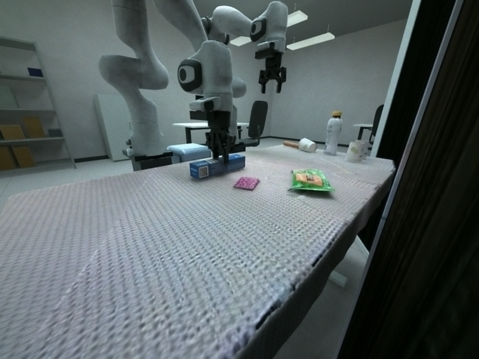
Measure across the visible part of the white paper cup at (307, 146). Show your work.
Physical span ≈ 10.4 cm
Endpoints: (299, 142), (315, 150)
Span in the image = sqrt((315 - 299)^2 + (150 - 142)^2) = 18 px
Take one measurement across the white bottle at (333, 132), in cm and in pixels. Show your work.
Physical span ≈ 19.5 cm
Endpoints: (330, 154), (336, 115)
Span in the image = sqrt((336 - 330)^2 + (154 - 115)^2) = 39 px
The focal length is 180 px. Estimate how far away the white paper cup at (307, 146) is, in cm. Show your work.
Distance = focal length * physical span / span in the image = 180 * 10.4 / 18 = 104.0 cm
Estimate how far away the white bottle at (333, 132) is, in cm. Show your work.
Distance = focal length * physical span / span in the image = 180 * 19.5 / 39 = 90.0 cm
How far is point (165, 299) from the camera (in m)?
0.198
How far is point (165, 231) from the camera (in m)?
0.313
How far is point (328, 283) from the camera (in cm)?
102.8
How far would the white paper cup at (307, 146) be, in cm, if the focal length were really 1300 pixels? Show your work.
Distance = focal length * physical span / span in the image = 1300 * 10.4 / 18 = 751.1 cm
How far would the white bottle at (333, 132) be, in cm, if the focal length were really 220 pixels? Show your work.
Distance = focal length * physical span / span in the image = 220 * 19.5 / 39 = 110.0 cm
